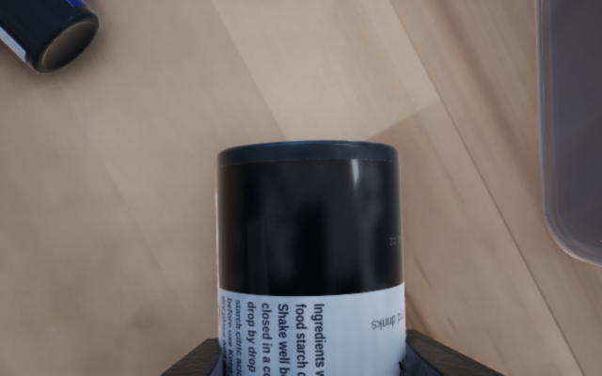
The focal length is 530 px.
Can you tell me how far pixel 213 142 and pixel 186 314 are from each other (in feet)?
0.148

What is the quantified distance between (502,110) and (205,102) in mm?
84

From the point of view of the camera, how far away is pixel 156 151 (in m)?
0.136

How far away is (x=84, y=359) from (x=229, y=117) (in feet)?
0.234

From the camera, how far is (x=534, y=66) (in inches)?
6.03

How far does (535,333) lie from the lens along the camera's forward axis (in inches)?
5.94

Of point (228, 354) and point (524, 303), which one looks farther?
point (524, 303)

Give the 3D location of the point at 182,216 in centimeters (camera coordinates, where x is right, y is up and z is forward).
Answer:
(-3.1, -0.7, 13.6)

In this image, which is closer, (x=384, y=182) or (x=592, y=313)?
(x=384, y=182)

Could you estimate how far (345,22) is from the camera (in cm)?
14.5

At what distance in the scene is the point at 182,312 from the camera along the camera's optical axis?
136 mm

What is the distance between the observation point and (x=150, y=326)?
0.134 meters

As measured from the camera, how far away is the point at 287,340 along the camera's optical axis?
0.084m

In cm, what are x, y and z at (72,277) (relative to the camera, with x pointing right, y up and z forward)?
(-5.7, -2.2, 13.2)

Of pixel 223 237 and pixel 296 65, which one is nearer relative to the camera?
pixel 223 237

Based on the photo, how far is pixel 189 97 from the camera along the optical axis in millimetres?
137

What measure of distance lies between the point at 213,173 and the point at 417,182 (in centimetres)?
5.6
